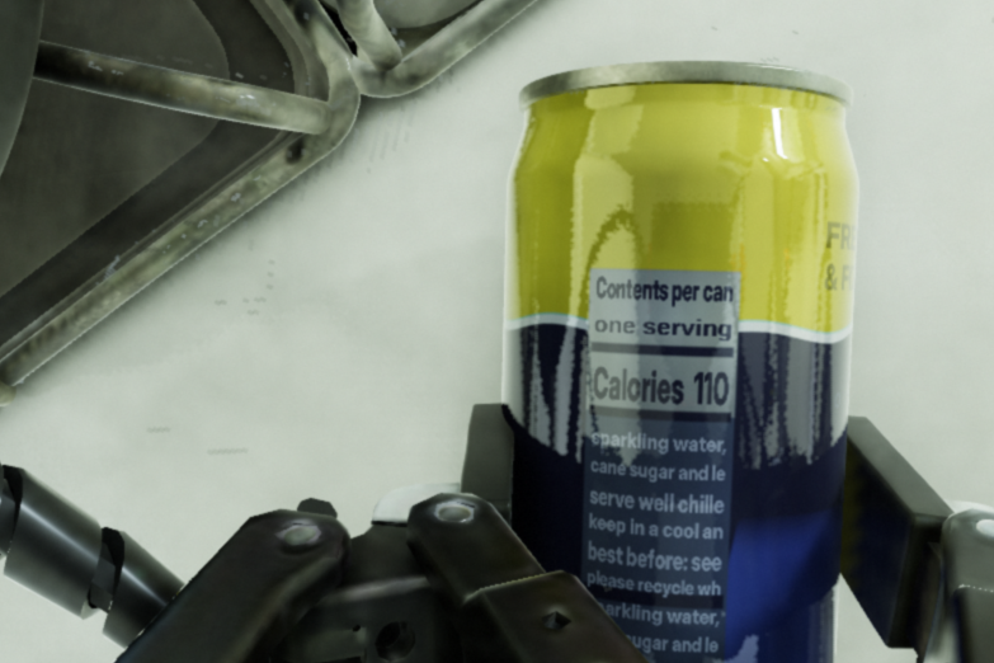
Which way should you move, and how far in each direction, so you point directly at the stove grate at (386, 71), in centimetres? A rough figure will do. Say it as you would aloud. five centimetres left and six centimetres up
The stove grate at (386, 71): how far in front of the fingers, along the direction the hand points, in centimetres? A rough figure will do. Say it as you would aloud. six centimetres
